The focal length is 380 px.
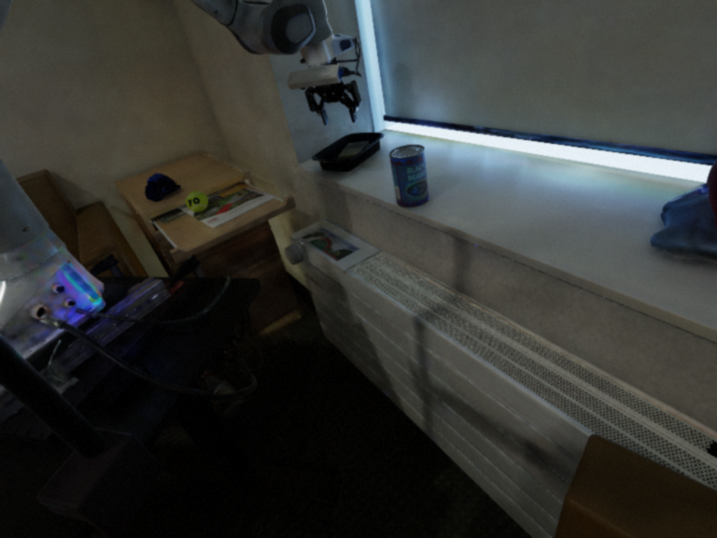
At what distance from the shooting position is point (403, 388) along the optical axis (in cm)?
103.1

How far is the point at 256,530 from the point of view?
1.096 m

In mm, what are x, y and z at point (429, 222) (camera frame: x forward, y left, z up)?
(786, -146, 95)

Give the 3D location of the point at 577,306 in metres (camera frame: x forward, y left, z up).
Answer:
(0.605, -0.345, -0.060)

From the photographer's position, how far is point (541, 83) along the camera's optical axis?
2.788ft

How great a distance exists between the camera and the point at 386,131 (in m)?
1.334

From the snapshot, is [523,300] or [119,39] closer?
[523,300]

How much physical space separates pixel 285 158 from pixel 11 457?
102.6cm

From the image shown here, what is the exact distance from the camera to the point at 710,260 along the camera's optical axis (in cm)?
51.8

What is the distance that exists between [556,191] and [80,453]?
0.876 meters

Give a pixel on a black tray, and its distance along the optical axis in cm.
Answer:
(323, 157), 114.6 cm

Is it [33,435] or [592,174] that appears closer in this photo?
[33,435]

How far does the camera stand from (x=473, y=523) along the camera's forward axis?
3.315 feet

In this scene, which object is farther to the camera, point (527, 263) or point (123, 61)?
point (123, 61)

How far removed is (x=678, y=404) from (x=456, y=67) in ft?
2.886

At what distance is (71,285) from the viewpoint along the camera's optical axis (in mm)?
637

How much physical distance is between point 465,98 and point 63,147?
59.06 inches

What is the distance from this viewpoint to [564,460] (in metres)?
0.608

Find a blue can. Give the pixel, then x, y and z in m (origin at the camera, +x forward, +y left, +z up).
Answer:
[402, 174], at (0.793, -0.092, 0.196)
